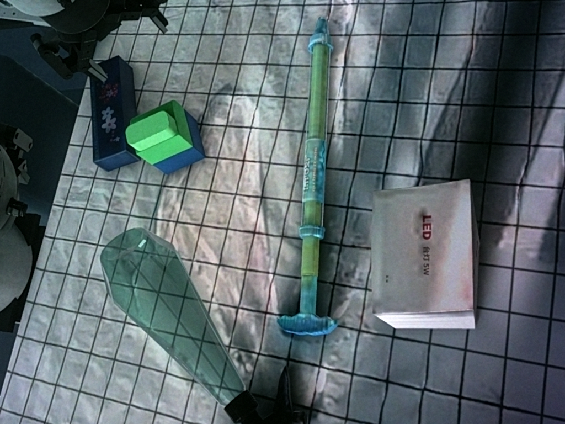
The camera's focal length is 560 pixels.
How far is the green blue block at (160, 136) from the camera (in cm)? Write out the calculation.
Actual size ~ 6.4 cm
Edge pixels: (149, 110), (169, 156)
Size in pixels = sqrt((169 - 149)**2 + (156 - 110)**2) = 50 px
Distance from the camera = focal length * actual size / size in pixels = 560 * 6.4 / 50 = 71.7 cm
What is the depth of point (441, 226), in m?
0.421
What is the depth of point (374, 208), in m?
0.439
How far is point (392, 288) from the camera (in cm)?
42.0
